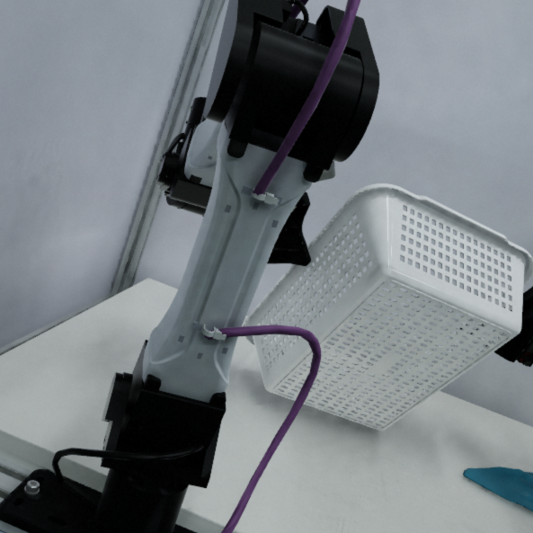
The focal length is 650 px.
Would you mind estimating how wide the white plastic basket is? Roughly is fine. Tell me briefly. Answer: The white plastic basket: about 32 cm.
